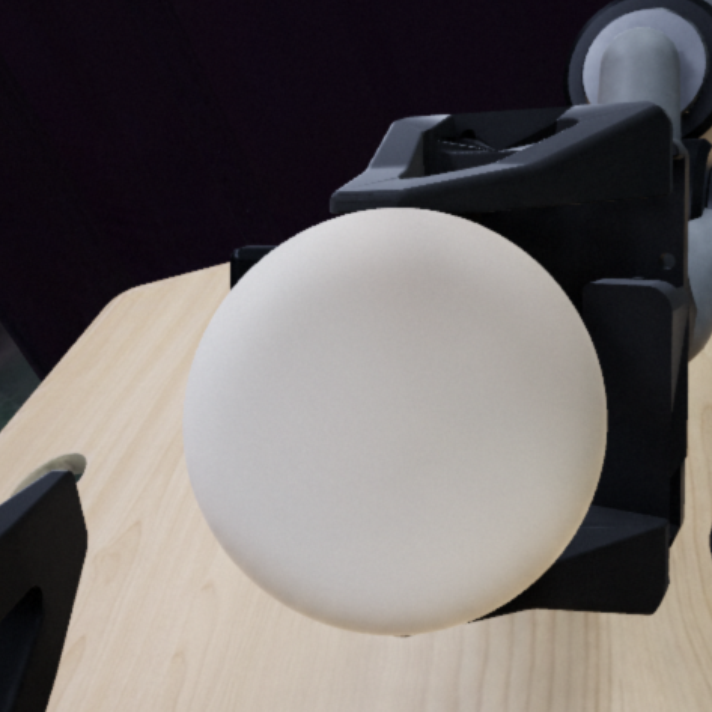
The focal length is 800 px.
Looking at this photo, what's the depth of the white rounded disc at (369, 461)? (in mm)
115 mm, roughly.
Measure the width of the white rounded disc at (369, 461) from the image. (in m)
My estimate is 0.062 m.
